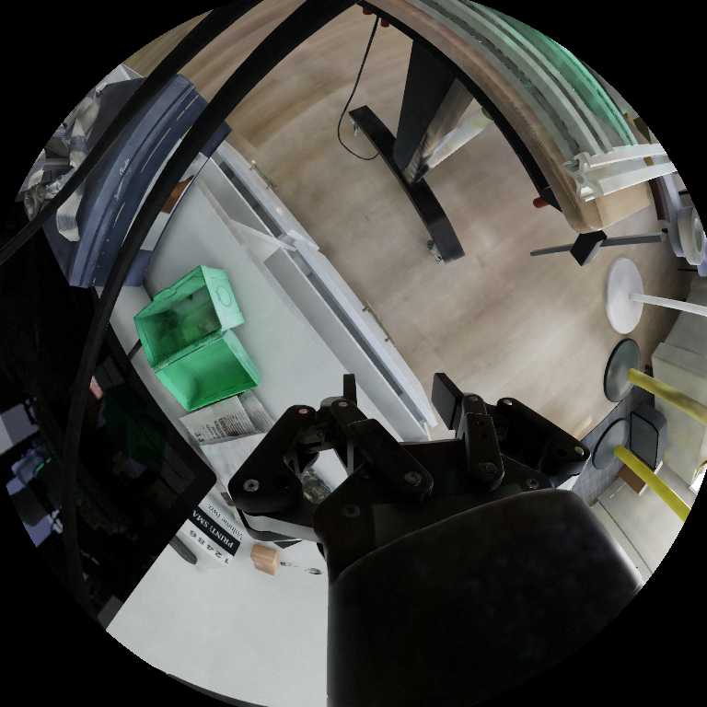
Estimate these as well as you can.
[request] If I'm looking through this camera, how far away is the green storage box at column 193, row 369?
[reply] 309 mm, roughly.
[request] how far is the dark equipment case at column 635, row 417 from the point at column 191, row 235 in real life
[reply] roughly 1989 mm
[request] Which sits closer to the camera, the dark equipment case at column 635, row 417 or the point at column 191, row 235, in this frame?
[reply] The point at column 191, row 235, I think.
